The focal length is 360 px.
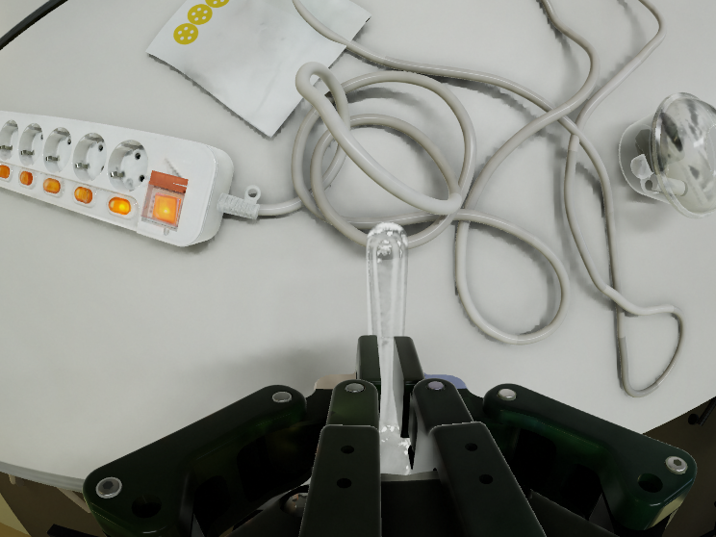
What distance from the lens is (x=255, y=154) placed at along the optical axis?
25.9cm

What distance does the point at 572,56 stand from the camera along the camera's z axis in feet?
0.788

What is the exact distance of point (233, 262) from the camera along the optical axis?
0.274 metres

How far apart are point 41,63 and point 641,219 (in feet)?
2.022

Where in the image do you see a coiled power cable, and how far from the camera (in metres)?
(346,144), 0.167 metres

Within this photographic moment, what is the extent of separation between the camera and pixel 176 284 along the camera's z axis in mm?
277

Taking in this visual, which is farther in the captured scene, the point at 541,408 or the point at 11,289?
the point at 11,289

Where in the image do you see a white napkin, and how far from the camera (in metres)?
(247, 59), 0.239 metres

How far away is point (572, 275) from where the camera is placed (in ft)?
0.902

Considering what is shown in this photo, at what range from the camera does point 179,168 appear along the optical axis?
0.729 feet

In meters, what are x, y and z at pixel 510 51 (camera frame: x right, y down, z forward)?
(0.122, -0.177, 0.242)

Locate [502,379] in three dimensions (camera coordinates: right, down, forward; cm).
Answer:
(12.7, 9.7, 29.2)

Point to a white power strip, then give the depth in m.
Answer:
(84, 153), 0.231 m

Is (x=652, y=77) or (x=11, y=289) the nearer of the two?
(x=652, y=77)

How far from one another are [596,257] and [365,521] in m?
0.312

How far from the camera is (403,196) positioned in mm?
178

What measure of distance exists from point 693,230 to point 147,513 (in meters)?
0.454

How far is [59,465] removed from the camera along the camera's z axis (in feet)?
1.061

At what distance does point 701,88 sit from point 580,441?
0.438 metres

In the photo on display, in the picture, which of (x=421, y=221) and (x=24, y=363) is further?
(x=24, y=363)
